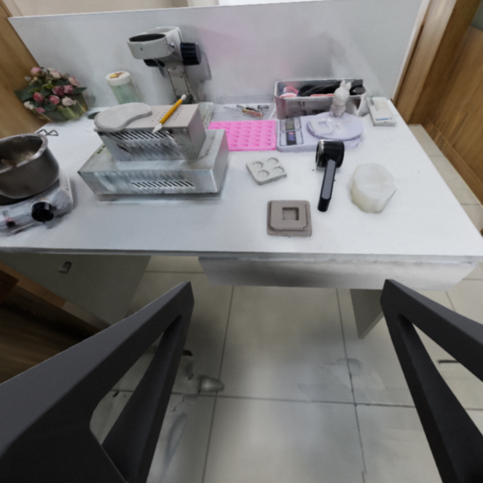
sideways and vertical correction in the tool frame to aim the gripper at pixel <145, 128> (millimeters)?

To center pixel <145, 128> on the tool axis, the gripper moves 224 mm to the left and 36 mm up.

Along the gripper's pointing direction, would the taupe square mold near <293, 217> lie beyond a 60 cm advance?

No.

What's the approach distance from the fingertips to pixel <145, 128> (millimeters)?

340 mm along the approach axis.

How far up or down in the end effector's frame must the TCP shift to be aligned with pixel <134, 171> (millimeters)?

The TCP, moving up or down in the gripper frame to center on pixel <134, 171>, needs to go 40 mm down.

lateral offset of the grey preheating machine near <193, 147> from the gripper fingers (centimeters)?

15.0 cm to the left, more or less.

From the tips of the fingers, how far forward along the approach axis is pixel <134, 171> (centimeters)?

It's 33.9 cm.

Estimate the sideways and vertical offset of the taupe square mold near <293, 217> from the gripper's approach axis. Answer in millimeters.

To center the taupe square mold near <293, 217> on the tool axis, the gripper moves 30 mm to the right and 112 mm down.

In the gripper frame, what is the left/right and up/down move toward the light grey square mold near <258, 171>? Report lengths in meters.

Shift 0.039 m to the left and 0.063 m down.

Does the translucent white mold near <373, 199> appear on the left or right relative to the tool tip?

Right, as far as I can tell.

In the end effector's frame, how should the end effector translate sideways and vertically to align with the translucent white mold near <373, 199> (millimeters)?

To line the gripper up with the translucent white mold near <373, 199> in its own frame, it should move 169 mm to the right and 78 mm down.

